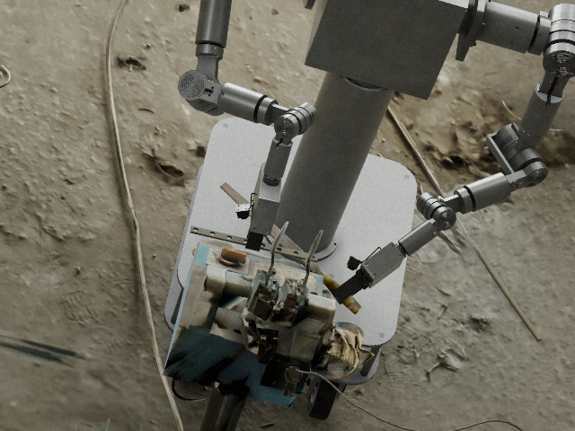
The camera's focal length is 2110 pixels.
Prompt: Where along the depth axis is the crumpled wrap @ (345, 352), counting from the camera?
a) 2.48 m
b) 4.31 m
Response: b) 4.31 m

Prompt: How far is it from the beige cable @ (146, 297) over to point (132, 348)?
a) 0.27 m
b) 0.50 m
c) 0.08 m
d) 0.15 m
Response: d) 0.15 m

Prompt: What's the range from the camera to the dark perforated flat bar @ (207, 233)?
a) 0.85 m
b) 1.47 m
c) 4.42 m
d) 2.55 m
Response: c) 4.42 m

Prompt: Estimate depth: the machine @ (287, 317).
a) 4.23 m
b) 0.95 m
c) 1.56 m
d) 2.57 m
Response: a) 4.23 m

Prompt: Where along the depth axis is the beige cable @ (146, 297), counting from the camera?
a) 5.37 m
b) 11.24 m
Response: a) 5.37 m

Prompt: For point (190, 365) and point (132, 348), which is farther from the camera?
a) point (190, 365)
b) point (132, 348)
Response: b) point (132, 348)

